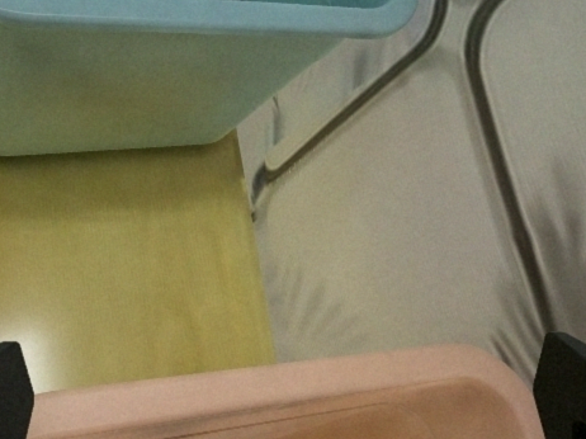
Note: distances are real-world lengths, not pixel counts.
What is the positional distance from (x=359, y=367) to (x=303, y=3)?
0.758 ft

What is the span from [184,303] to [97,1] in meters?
0.210

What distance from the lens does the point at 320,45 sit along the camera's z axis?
0.319 meters

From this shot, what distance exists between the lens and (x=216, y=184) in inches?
17.04

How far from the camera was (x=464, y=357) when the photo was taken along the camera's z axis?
0.251m

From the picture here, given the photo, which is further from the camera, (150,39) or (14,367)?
(150,39)

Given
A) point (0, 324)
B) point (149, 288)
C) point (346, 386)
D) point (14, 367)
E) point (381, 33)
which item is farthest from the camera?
point (149, 288)

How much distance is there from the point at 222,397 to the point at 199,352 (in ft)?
0.630

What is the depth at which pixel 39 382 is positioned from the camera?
340mm

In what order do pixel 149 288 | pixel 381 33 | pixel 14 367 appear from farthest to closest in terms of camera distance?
pixel 149 288, pixel 381 33, pixel 14 367

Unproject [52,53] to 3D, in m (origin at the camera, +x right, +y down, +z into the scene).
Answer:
(-0.099, -0.068, 0.263)

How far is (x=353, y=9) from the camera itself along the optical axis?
0.290 meters

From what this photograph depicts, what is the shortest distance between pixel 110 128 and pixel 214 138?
0.269 feet

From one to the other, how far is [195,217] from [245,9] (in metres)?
0.184

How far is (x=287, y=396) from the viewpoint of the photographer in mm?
210

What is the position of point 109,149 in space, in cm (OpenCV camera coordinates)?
(-11.4, -4.4, 39.7)

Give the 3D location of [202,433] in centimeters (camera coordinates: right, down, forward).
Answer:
(-3.5, 8.1, 24.3)

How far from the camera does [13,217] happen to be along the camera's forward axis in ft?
1.188

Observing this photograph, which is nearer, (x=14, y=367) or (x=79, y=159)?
(x=14, y=367)

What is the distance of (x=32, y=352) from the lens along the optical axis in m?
0.343

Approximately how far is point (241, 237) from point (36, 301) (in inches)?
5.36

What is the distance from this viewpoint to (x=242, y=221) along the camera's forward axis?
433 millimetres

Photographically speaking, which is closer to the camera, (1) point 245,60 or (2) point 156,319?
(1) point 245,60
